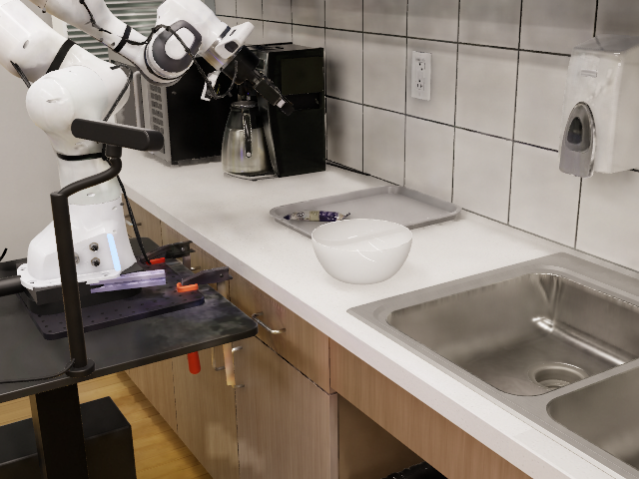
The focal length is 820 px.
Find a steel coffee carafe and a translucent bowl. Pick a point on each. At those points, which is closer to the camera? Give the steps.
Steel coffee carafe: at (247, 145), depth ≈ 230.0 cm
Translucent bowl: at (349, 258), depth ≈ 153.7 cm
Comparison: 153.7 < 230.0
Closer: translucent bowl
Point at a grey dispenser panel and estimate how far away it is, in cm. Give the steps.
Location: (572, 157)
Edges: (575, 176), (584, 101)
Size in pixels = √((584 - 575)² + (176 - 101)²) = 76 px
Actual size ≈ 14.2 cm
Distance = focal length · actual size / size in pixels = 820 · 14.2 / 76 = 153.2 cm
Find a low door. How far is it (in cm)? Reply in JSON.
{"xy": [157, 378], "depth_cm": 255.1}
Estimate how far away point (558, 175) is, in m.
1.769
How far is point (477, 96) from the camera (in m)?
1.941
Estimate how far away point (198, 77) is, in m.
2.489
